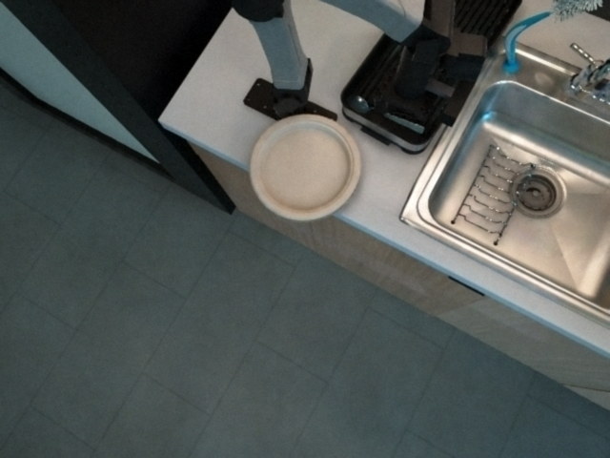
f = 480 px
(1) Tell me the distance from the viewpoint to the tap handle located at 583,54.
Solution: 88.9 centimetres
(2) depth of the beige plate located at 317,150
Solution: 96.6 centimetres
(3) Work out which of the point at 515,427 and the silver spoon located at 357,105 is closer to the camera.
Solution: the silver spoon located at 357,105
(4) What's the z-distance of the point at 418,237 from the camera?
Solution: 92.8 centimetres
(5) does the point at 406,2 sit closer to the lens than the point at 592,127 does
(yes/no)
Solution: yes
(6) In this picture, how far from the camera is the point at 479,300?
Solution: 106.7 centimetres
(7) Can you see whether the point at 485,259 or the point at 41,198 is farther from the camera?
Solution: the point at 41,198
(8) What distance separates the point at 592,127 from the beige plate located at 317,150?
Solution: 56.7 centimetres
